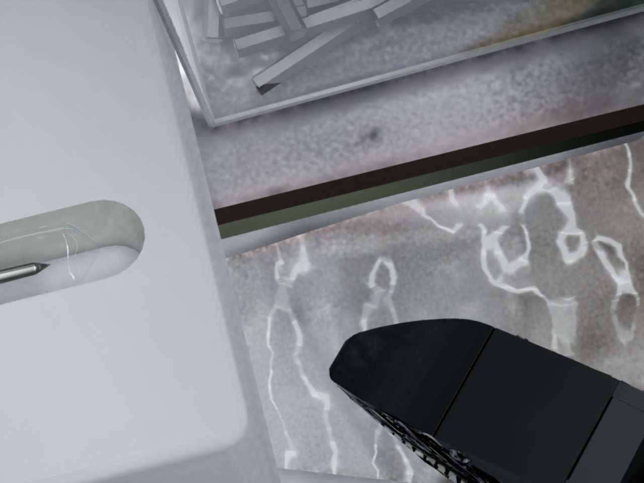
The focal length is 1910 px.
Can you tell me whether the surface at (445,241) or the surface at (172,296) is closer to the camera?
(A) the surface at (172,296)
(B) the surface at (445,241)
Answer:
A
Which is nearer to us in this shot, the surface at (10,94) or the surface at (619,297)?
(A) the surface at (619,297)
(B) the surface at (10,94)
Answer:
B
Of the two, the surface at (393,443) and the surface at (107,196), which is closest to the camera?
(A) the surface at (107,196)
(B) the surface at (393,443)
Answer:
A
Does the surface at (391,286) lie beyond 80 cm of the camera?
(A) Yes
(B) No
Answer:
B
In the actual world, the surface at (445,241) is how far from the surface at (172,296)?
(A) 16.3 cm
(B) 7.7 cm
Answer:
A
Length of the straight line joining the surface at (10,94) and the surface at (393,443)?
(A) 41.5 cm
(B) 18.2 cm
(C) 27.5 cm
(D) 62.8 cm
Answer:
B
